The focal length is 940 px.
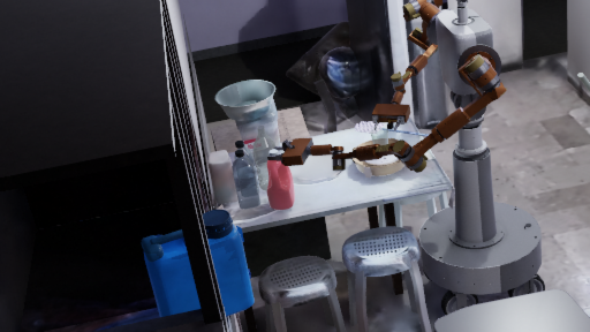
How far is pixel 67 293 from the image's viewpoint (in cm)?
344.9

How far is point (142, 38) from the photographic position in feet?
8.033

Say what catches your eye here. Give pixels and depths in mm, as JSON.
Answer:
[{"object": "grey stool", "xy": [286, 281], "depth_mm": 4019}, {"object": "round basin", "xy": [249, 102], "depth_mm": 4401}, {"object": "red jug", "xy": [278, 200], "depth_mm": 3945}, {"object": "round beige container", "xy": [368, 171], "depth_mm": 4069}, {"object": "clear bottle", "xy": [242, 172], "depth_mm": 3941}]

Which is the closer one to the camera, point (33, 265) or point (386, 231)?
point (33, 265)

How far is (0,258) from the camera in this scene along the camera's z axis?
3.227m

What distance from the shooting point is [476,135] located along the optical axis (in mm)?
3979

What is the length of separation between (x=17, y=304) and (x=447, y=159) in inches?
117.24

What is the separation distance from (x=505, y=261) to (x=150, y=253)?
1842mm

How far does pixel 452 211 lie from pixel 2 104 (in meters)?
2.696

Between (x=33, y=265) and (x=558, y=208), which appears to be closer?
(x=33, y=265)

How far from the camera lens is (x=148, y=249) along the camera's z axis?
2808 mm

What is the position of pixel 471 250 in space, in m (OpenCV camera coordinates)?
(0.779, 0.373, 4.161)

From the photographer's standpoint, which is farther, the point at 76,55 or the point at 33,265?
the point at 33,265

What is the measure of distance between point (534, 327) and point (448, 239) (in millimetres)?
1353

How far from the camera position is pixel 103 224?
12.619ft

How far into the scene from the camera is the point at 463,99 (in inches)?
151.98

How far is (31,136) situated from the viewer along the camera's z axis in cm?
201.4

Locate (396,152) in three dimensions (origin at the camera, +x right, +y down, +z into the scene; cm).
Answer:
(38.1, -4.9, 352.7)
